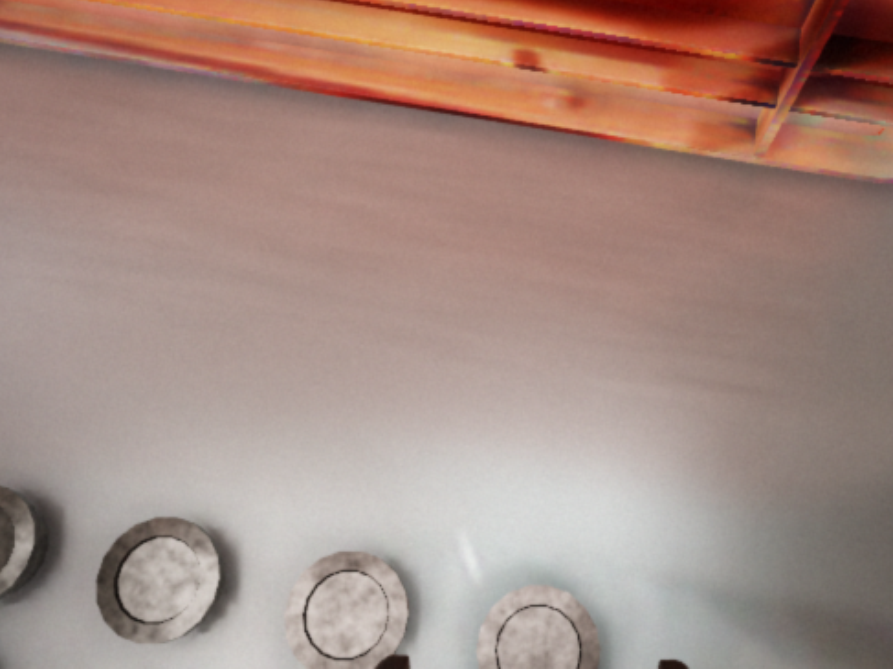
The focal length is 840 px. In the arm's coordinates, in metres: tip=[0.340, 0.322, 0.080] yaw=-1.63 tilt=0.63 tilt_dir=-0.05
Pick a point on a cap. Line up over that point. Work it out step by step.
Cap: at (358, 587)
Where the gripper would land: (530, 662)
Gap right in the image ≈ -0.034 m
Gap up in the image ≈ 0.013 m
Image right, in the arm's axes = (cos(yaw), sin(yaw)) = (cos(-1.63), sin(-1.63)) = (-0.059, -0.998)
Image up, in the arm's axes = (-sin(yaw), cos(yaw)) = (0.998, -0.059)
Move = gap right × image right + gap up × image up = -0.034 × (-0.059, -0.998) + 0.013 × (0.998, -0.059) = (0.015, 0.033) m
New position = tip + move = (0.340, 0.322) + (0.015, 0.033) = (0.355, 0.355) m
Distance to move = √(0.015² + 0.033²) = 0.036 m
Already lined up (within 0.02 m)? 0.036 ≥ 0.02, so no
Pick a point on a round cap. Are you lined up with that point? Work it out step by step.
Round cap: at (147, 598)
Where the gripper would land: (530, 662)
Gap right in the image ≈ -0.075 m
Gap up in the image ≈ 0.011 m
Image right, in the arm's axes = (cos(yaw), sin(yaw)) = (cos(-1.63), sin(-1.63)) = (-0.059, -0.998)
Image up, in the arm's axes = (-sin(yaw), cos(yaw)) = (0.998, -0.059)
Move = gap right × image right + gap up × image up = -0.075 × (-0.059, -0.998) + 0.011 × (0.998, -0.059) = (0.015, 0.074) m
New position = tip + move = (0.340, 0.322) + (0.015, 0.074) = (0.355, 0.396) m
Distance to move = √(0.015² + 0.074²) = 0.076 m
Lined up (within 0.02 m)? 0.076 ≥ 0.02, so no
